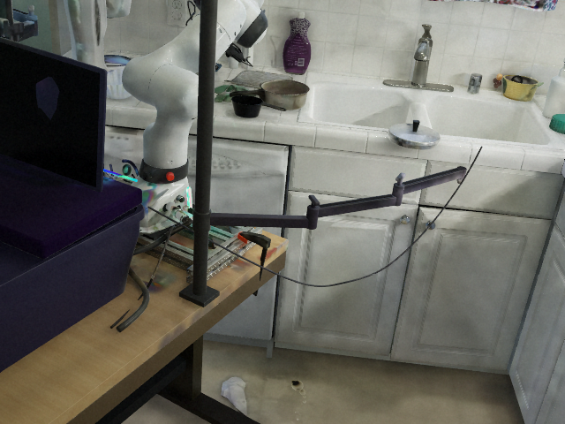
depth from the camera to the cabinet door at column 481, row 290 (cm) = 223
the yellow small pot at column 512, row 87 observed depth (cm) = 244
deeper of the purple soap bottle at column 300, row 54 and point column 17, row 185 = purple soap bottle at column 300, row 54
